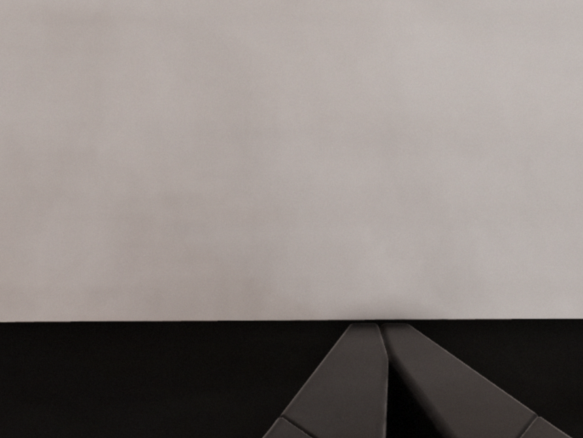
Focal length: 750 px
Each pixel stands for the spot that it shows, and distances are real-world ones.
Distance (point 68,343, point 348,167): 6.7 cm
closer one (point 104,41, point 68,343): point 104,41
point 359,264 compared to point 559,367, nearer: point 359,264
